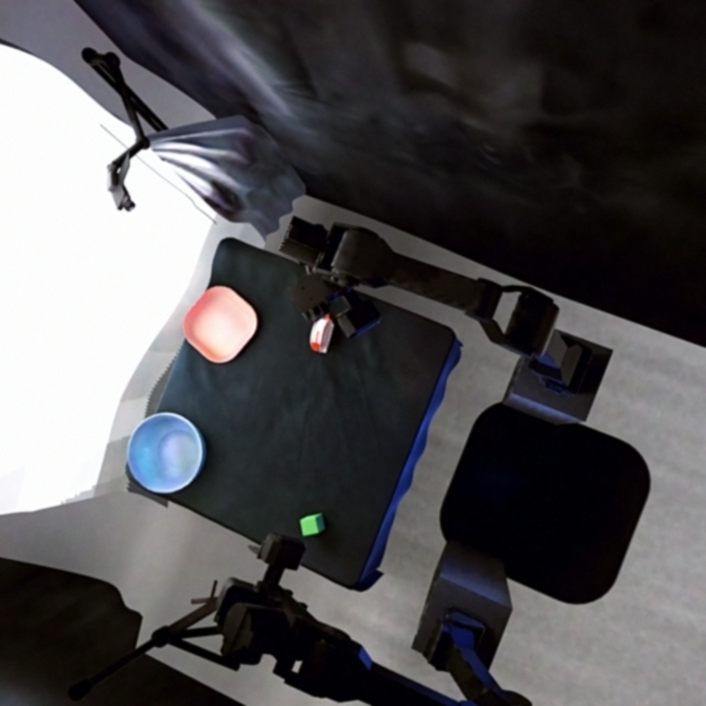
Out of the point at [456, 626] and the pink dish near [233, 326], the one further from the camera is the pink dish near [233, 326].
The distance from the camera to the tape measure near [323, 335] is 4.4 ft.
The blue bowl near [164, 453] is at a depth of 4.7 ft.
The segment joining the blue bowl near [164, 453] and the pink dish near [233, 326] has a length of 0.9 ft.
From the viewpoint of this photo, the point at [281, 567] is 3.4 ft away.
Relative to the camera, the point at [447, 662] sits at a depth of 3.7 ft.
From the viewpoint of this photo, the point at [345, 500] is 4.5 ft away.
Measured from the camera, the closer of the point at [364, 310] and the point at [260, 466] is the point at [364, 310].
